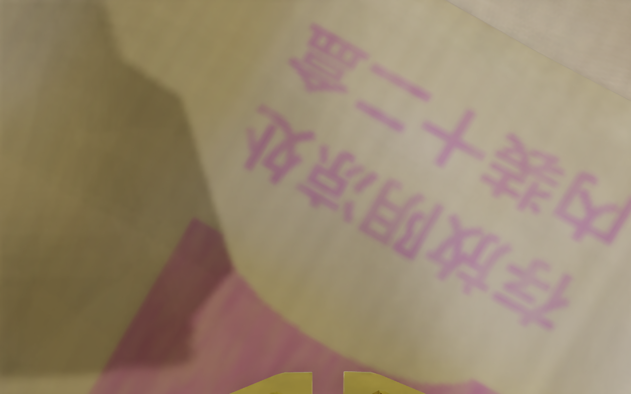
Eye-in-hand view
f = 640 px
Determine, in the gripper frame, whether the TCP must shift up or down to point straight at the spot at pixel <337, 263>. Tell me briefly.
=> Move the gripper down.
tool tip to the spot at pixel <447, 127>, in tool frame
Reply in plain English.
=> 2.8cm to the right, 1.0cm up and 7.5cm forward in the gripper frame.
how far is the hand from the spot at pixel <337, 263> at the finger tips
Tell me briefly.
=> The gap is 6.1cm.
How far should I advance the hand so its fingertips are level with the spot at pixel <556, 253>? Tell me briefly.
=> 5.7cm ahead.
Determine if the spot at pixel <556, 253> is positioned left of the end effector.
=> no
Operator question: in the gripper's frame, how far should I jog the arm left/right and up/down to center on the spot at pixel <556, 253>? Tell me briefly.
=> Move the gripper 5.3cm to the right and 1.4cm down.
